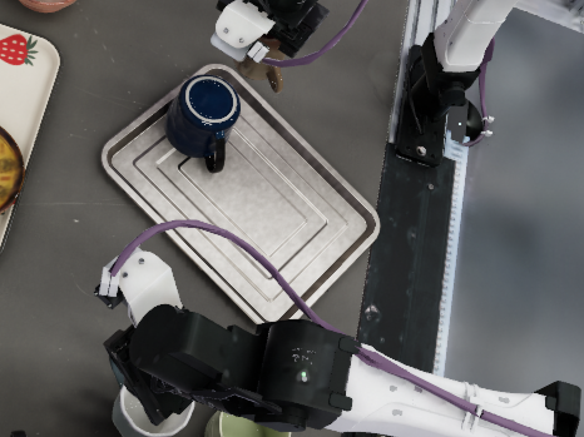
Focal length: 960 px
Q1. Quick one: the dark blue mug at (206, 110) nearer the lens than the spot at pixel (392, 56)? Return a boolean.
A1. True

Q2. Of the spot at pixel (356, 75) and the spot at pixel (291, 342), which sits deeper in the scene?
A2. spot at pixel (356, 75)

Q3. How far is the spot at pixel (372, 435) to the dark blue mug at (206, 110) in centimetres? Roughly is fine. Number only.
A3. 47

